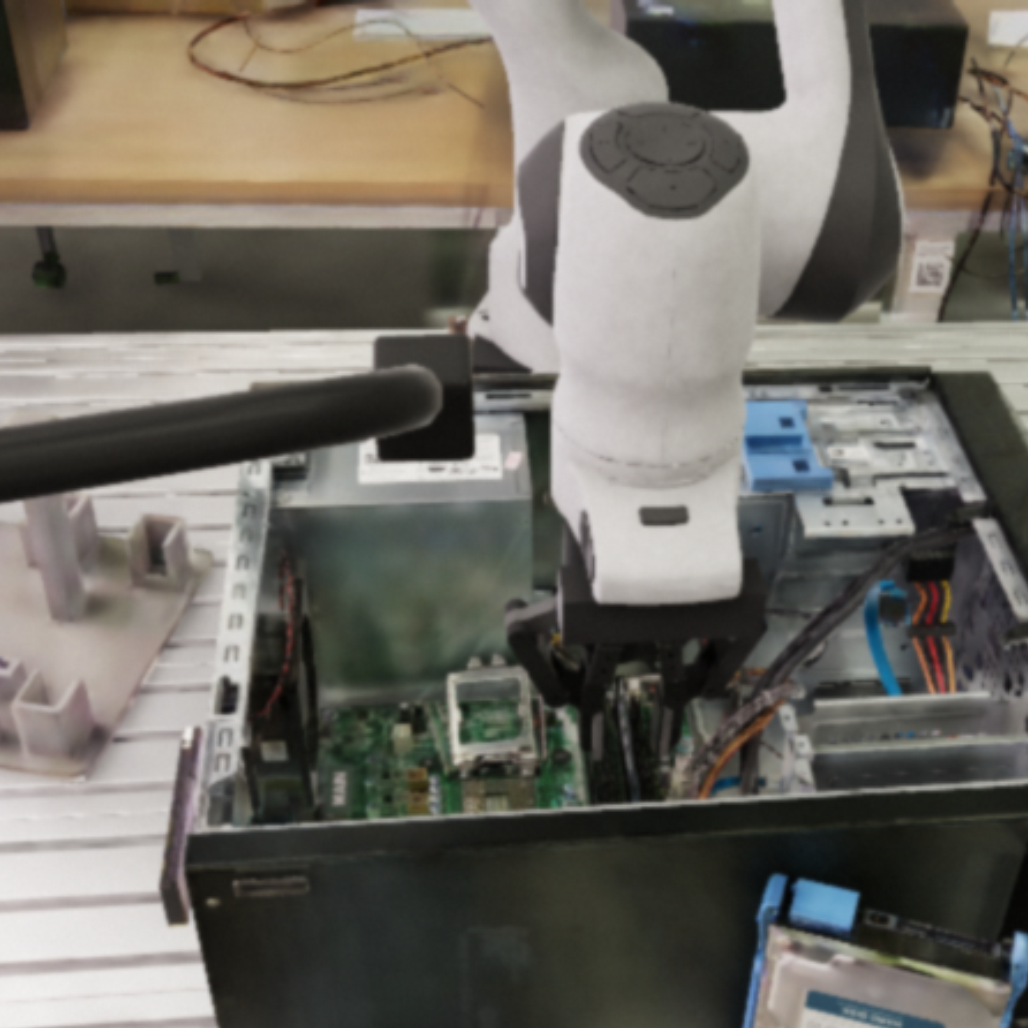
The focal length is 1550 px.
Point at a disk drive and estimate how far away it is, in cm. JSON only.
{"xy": [927, 1006], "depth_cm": 64.7}
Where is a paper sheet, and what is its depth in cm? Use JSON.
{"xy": [1001, 35], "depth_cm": 196.3}
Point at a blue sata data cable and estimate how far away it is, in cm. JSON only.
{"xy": [883, 609], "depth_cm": 72.8}
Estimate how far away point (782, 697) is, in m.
0.857
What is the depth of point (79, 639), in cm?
96.4
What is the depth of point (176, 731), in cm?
91.7
